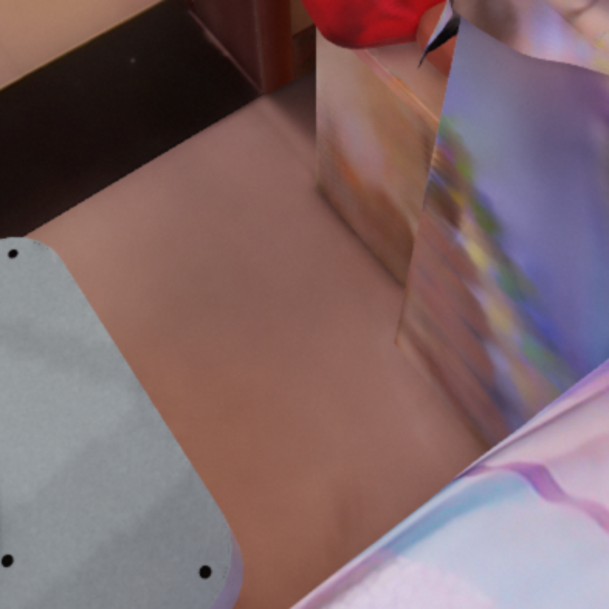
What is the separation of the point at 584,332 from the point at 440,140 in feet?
0.716

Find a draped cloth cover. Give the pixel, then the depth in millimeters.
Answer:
(499, 10), 614 millimeters

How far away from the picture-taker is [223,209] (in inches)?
56.29

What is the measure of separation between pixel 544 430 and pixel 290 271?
2.422ft

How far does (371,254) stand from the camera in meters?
1.393

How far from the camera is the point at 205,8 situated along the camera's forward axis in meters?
1.528

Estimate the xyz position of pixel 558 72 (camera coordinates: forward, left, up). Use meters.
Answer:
(0.607, -0.179, 0.165)

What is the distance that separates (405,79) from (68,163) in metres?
0.723

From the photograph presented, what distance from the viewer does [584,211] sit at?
68.6 centimetres

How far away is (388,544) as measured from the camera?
0.702 meters

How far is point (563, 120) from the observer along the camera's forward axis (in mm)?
637

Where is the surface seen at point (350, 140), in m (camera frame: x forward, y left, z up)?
(1.197, -0.065, 0.231)

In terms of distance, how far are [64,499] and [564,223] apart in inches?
22.26

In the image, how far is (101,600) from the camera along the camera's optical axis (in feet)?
2.850

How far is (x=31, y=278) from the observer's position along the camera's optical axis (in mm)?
1006
